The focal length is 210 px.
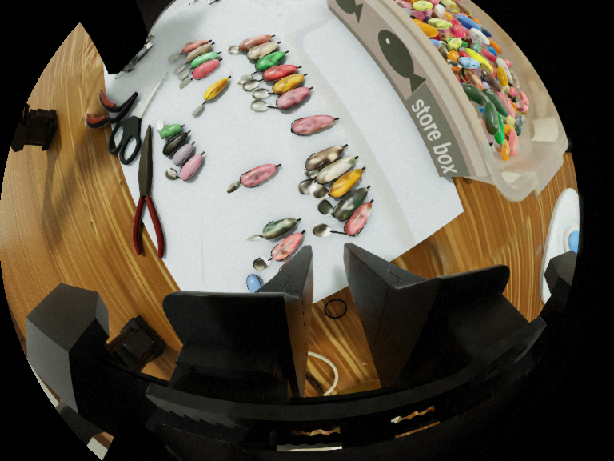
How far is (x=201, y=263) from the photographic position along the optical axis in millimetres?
200

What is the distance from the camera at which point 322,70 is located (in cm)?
16.8

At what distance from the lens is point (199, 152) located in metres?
0.181

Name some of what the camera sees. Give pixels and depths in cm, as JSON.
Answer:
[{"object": "red handled needle nose pliers", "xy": [147, 155], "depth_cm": 17.2}]

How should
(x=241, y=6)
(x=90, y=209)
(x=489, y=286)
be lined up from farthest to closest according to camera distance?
(x=90, y=209) > (x=241, y=6) > (x=489, y=286)

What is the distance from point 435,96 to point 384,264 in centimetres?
14.0

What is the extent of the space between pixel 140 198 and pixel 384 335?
250mm

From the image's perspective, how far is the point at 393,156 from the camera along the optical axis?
0.183 metres

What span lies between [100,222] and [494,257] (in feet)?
1.762

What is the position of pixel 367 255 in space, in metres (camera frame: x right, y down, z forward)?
(0.026, 0.011, 0.088)

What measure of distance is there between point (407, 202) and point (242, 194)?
157 millimetres

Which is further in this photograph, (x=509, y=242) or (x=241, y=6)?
(x=509, y=242)

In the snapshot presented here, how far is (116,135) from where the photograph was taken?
174mm

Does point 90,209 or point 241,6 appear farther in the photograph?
point 90,209

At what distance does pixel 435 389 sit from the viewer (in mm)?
26

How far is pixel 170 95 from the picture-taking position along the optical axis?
169 millimetres

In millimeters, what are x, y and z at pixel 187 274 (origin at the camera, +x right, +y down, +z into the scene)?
(-130, 48, 203)

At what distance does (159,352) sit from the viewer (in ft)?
0.675
